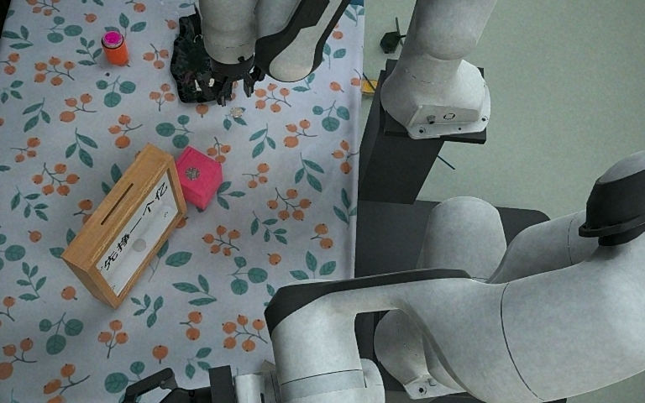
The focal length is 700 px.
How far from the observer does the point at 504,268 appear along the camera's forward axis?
808mm

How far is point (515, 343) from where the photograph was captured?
59.1 cm

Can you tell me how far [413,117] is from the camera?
135.4 centimetres

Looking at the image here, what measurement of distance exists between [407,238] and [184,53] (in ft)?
2.698

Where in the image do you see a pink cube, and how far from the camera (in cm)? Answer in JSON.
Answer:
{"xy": [210, 168], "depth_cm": 126.5}

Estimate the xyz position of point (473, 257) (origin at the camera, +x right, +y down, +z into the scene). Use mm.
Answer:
(189, 70, 881)

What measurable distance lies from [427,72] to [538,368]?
0.761 metres

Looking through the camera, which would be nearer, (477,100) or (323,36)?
(323,36)

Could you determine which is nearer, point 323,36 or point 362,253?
point 323,36

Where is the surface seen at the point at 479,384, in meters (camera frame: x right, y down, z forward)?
(0.138, 0.161, 0.620)

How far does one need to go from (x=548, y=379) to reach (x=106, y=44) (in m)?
1.089

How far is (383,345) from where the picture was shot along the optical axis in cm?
118.1

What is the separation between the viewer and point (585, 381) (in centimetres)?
57.7

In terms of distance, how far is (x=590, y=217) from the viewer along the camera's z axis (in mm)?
624

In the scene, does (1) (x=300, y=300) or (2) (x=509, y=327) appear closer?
(2) (x=509, y=327)

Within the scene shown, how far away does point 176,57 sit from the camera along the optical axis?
1.415 meters

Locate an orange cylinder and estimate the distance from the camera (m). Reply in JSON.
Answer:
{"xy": [119, 56], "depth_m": 1.393}

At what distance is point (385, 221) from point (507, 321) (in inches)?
52.63

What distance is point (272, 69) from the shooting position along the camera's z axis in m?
1.028
